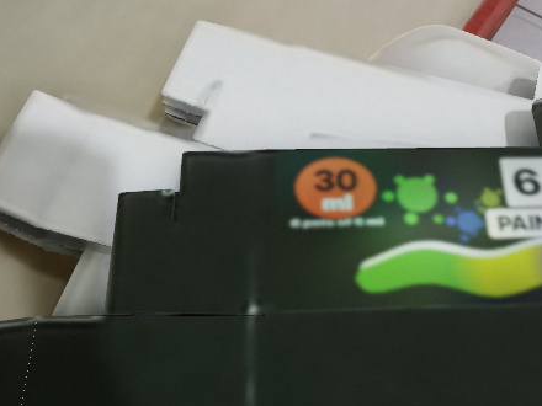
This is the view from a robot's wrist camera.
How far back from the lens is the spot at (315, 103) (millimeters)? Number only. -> 155
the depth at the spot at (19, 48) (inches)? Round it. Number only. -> 6
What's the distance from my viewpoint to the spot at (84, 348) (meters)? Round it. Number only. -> 0.11
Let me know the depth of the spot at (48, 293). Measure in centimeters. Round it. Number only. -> 22
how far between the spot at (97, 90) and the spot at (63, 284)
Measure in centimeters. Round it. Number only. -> 7
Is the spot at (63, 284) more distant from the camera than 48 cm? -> No.
